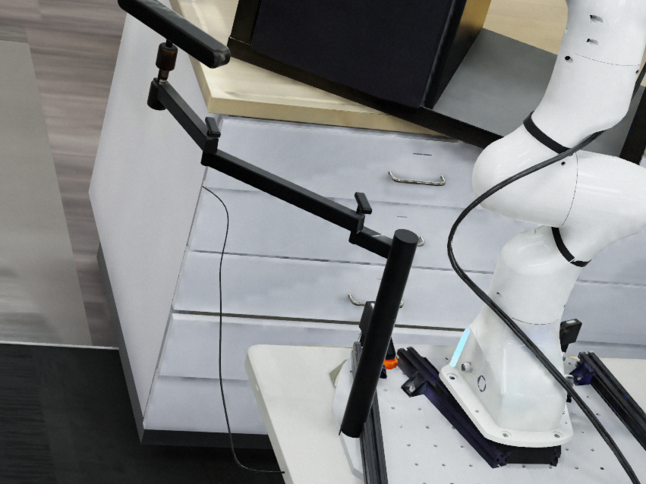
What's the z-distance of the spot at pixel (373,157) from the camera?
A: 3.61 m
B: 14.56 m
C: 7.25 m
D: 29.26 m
A
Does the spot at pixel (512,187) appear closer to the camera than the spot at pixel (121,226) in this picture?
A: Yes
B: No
A
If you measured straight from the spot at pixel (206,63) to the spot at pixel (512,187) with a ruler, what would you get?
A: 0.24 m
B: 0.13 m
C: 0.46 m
C
